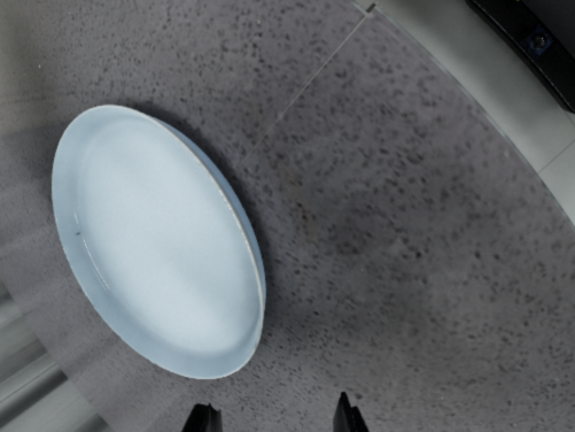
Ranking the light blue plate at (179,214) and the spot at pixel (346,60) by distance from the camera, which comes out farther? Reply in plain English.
The light blue plate at (179,214), it's more distant.
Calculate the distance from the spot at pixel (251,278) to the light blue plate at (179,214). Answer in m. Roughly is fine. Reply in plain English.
About 0.05m, straight-line.
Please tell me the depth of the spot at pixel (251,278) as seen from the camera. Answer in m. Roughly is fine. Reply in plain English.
Close to 0.17m.
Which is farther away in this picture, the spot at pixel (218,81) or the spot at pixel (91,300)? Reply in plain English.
That's the spot at pixel (91,300).
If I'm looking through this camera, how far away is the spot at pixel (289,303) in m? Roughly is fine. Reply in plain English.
0.17m.
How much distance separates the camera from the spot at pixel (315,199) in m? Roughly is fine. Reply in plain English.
About 0.14m.
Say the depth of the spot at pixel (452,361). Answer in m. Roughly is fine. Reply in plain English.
0.14m, roughly.
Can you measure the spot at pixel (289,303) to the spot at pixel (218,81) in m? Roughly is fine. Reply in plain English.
Estimated: 0.11m.
